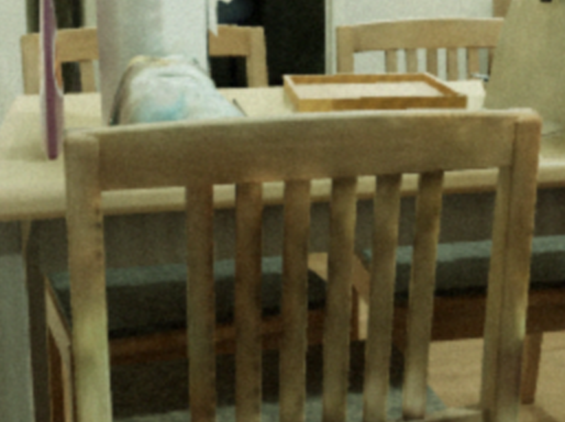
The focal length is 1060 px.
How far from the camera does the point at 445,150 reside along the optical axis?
1.02 metres

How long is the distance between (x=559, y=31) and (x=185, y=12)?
52.8cm

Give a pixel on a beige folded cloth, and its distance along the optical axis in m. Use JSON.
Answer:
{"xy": [550, 60], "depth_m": 1.476}

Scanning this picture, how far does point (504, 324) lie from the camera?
1.13 metres

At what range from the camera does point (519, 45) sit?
5.078 feet

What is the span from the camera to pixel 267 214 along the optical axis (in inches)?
50.00

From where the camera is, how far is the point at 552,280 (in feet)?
6.08

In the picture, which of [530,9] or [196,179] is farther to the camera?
[530,9]

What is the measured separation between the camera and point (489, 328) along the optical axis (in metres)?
1.16

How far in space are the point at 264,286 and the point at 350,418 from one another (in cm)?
53.7

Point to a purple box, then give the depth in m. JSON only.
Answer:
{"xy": [47, 106], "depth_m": 1.315}

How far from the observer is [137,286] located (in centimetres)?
188.0

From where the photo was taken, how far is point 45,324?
1.64 metres

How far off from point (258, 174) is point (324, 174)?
62 mm

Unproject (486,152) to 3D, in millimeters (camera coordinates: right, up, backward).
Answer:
(204, 58, -1043)

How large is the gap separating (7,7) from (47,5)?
1.15 meters

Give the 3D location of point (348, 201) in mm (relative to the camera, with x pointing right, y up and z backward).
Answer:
(64, 10, -1022)
